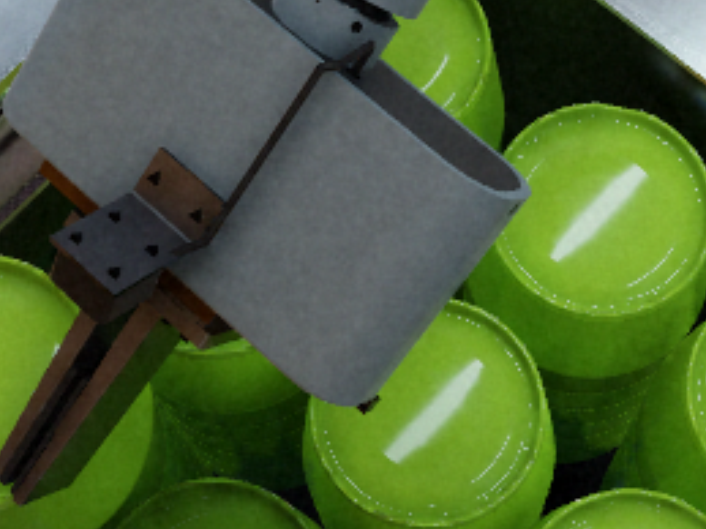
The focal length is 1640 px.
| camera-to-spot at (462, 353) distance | 25.8 in. |
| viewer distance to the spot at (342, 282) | 18.7 in. |
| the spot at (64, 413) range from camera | 20.9 in. |
